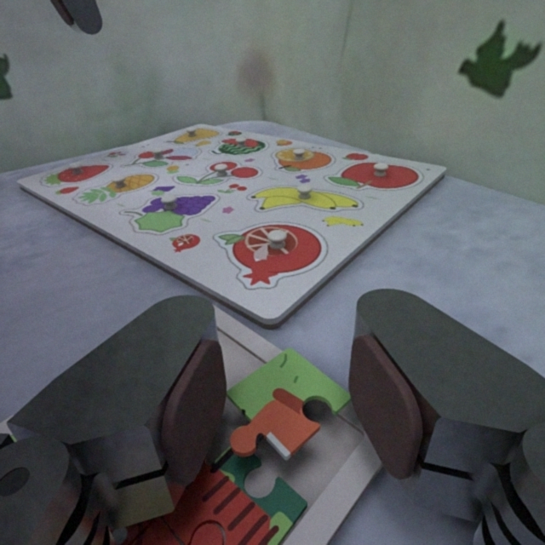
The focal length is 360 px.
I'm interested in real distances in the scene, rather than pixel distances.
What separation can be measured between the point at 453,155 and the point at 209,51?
1.070 feet

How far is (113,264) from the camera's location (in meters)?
0.219

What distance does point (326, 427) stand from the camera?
0.124 m

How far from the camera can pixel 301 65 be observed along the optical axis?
1.435ft

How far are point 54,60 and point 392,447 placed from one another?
47.2 centimetres

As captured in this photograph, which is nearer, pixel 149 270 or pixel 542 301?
pixel 542 301

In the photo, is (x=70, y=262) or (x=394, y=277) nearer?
(x=394, y=277)

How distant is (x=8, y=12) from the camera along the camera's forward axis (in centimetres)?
34.5

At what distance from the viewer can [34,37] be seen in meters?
0.365

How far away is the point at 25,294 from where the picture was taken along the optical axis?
0.655 ft

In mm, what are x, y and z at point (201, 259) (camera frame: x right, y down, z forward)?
(-40, -7, 204)

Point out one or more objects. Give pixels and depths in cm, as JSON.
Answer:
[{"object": "fruit peg puzzle board", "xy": [173, 251], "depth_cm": 21.2}, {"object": "apple peg", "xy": [404, 178], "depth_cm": 28.0}, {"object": "orange fruit peg", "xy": [301, 161], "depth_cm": 32.3}]

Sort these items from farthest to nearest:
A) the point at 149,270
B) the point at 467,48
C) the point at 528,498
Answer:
the point at 467,48, the point at 149,270, the point at 528,498

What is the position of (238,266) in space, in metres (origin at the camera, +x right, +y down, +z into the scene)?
(-0.018, -0.003, 0.196)

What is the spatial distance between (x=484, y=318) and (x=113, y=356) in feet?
0.509

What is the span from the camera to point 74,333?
17.2cm

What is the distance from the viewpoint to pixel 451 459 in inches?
3.04

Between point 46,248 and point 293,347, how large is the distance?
0.184m
